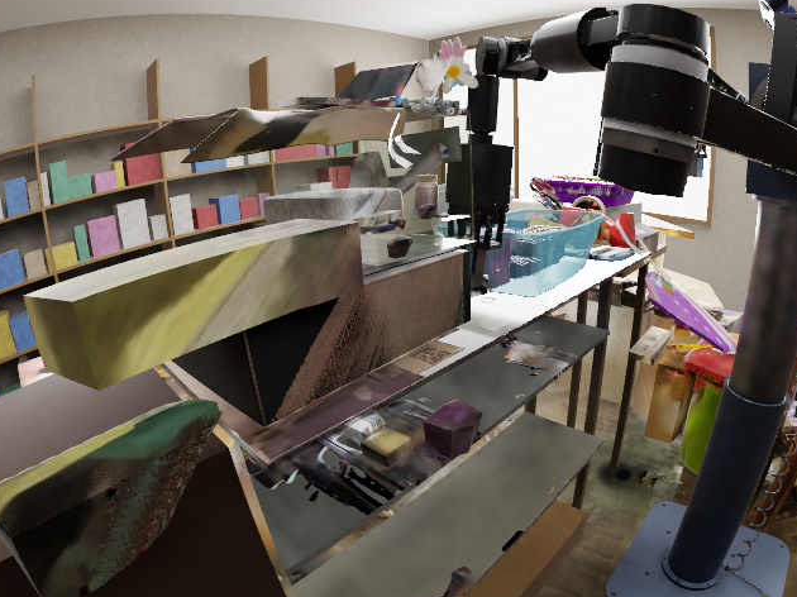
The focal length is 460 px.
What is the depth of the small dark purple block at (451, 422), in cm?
80.5
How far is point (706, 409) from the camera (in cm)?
175.7
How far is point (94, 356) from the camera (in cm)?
25.3
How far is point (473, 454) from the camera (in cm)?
133.6
